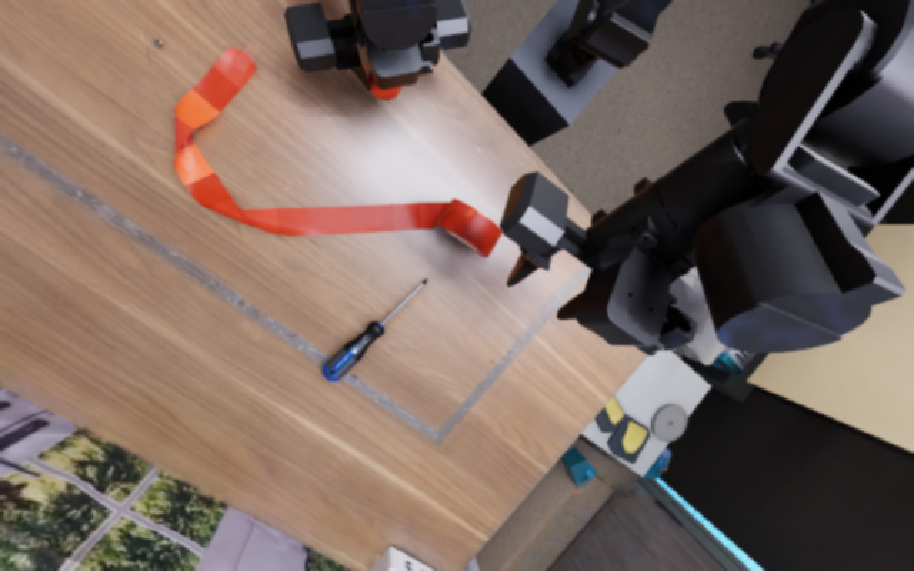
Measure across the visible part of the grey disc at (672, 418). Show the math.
Actual span ≈ 15.4 cm
Endpoints: (655, 435), (683, 408)
Span in the image = √((683 − 655)² + (435 − 408)²) = 39 px
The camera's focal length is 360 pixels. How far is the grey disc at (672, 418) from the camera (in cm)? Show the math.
Depth = focal length × actual span ÷ span in the image = 360 × 15.4 ÷ 39 = 142.2 cm
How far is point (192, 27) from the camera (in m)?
0.461
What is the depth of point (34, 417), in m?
0.475
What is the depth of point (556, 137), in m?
1.475
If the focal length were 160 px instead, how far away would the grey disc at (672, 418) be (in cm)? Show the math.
Depth = focal length × actual span ÷ span in the image = 160 × 15.4 ÷ 39 = 63.2 cm
